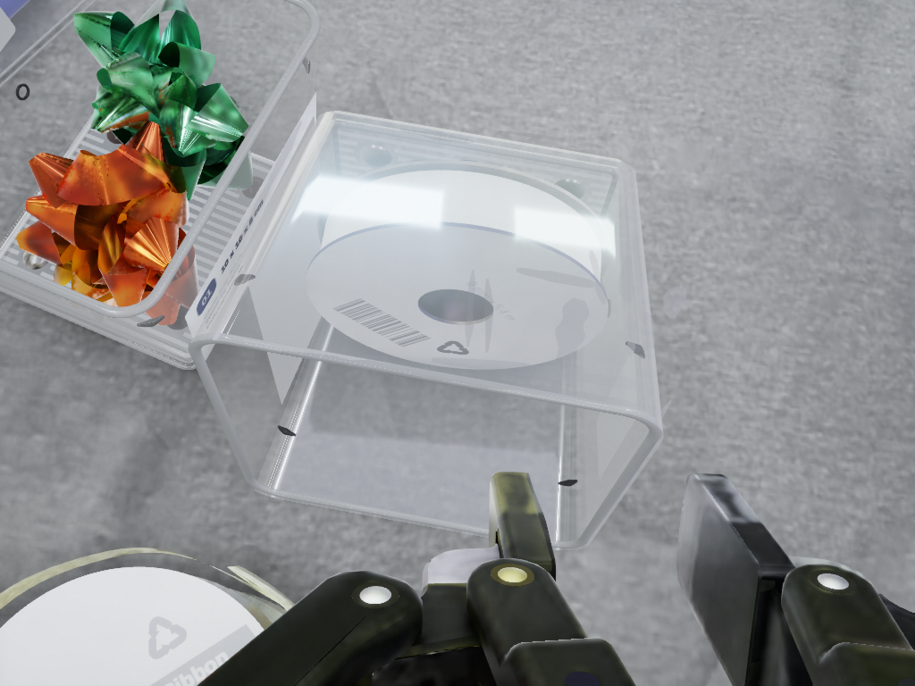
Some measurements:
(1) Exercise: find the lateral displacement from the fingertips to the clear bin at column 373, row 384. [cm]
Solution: 5.2 centimeters to the left, roughly.
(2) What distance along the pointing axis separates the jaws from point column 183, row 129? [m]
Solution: Looks like 0.104 meters.
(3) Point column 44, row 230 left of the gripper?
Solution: Yes
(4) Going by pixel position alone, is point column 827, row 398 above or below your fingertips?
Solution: In the picture, point column 827, row 398 is above the fingertips.
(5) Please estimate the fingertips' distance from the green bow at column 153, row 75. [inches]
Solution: It's 7.0 inches.
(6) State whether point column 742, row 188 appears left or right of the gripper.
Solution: Right for point column 742, row 188.
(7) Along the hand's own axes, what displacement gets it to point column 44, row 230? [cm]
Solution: Move the gripper 14.6 centimeters to the left, 4.2 centimeters up and 10.8 centimeters forward.
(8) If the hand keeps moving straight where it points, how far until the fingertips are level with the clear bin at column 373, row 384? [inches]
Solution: That'd be 4.5 inches.
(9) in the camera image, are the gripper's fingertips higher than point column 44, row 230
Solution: No.
